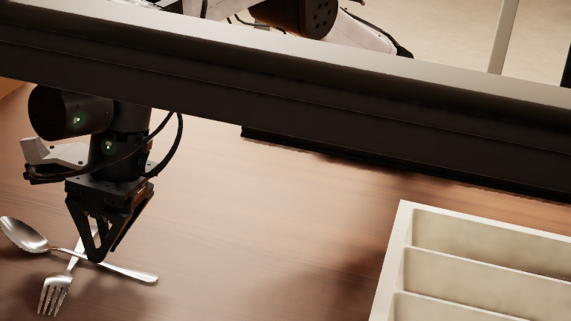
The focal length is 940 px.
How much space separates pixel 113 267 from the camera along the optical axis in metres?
1.017

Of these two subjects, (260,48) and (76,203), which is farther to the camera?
(76,203)

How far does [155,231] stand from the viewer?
1112 mm

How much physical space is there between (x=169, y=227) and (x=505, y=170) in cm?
70.4

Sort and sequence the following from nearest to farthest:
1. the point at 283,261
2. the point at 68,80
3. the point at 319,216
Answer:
the point at 68,80
the point at 283,261
the point at 319,216

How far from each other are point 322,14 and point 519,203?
439 mm

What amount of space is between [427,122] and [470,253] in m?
0.701

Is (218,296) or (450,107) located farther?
(218,296)

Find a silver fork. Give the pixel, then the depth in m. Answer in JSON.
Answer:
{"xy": [50, 280], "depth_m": 0.954}

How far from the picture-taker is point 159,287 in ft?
3.288

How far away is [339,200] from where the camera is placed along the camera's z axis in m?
1.258

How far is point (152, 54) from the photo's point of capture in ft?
1.599

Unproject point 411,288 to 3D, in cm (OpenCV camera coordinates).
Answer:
(14.3, 14.5, 106.2)

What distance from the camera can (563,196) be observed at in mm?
1352

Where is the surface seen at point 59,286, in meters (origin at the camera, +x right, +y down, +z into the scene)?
(-0.228, 0.128, 0.949)

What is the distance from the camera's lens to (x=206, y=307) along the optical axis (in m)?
0.978

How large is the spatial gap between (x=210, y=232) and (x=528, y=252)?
1.258 feet

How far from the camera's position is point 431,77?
1.683ft
